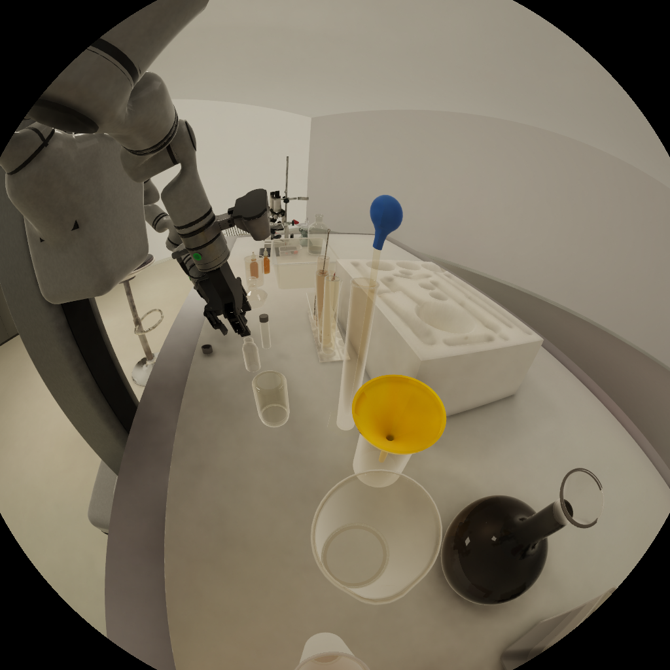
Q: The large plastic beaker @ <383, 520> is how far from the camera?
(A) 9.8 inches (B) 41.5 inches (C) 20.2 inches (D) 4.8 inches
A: A
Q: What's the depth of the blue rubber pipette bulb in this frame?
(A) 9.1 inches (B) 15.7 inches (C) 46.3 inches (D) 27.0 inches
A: A
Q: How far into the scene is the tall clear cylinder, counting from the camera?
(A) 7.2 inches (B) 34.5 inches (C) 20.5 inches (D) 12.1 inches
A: D
